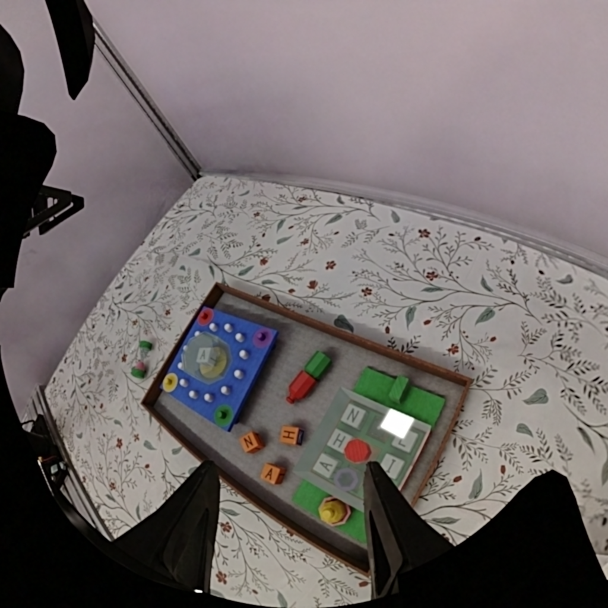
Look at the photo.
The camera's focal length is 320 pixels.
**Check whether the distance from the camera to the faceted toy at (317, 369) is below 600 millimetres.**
yep

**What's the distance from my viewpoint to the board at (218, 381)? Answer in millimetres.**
Around 386 millimetres.

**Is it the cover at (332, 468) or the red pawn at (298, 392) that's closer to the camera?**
The cover is nearer the lens.

